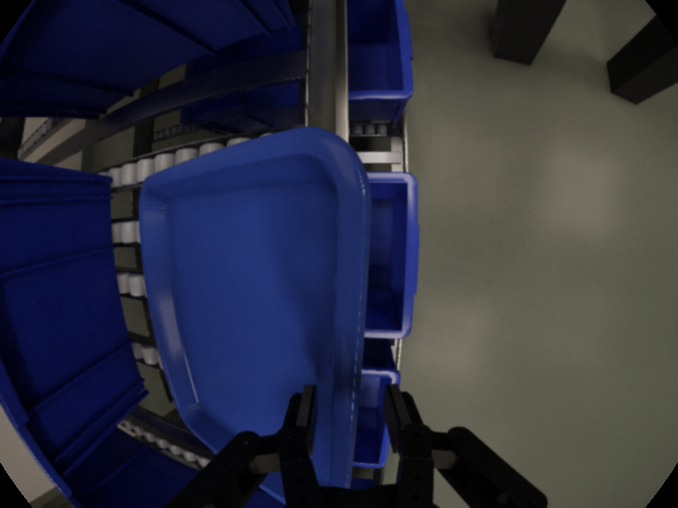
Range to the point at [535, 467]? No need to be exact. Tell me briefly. Around 0.81 meters.
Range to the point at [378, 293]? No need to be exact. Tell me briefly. Around 0.71 meters.
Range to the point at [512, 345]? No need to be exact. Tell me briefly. Around 0.82 meters.
